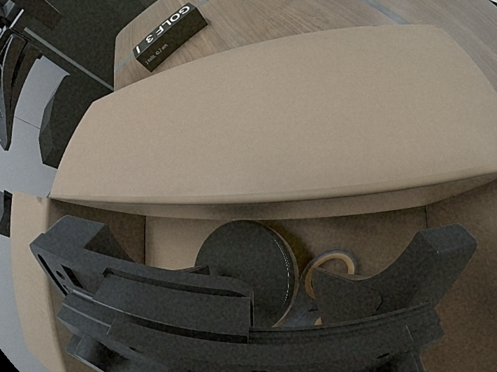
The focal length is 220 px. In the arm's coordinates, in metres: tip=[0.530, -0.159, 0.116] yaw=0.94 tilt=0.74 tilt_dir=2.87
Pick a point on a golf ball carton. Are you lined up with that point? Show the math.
Golf ball carton: pixel (164, 37)
Spot straight below the gripper: (269, 267)
Error right in the picture ~ -0.180 m
Error up in the picture ~ 0.317 m
Picture right, in the arm's axes = (cos(yaw), sin(yaw)) = (cos(0.94), sin(0.94)) = (0.590, 0.808)
Picture up, in the arm's axes = (-sin(yaw), cos(yaw)) = (-0.808, 0.590)
Move = error right * picture right + error up * picture up = -0.180 * (0.590, 0.808) + 0.317 * (-0.808, 0.590) = (-0.362, 0.042) m
Target = tip + move = (0.530, -0.159) + (-0.362, 0.042) = (0.168, -0.117) m
Length of the move = sqrt((-0.362)**2 + 0.042**2) = 0.364 m
Lined up (within 0.02 m)? 0.364 >= 0.02, so no
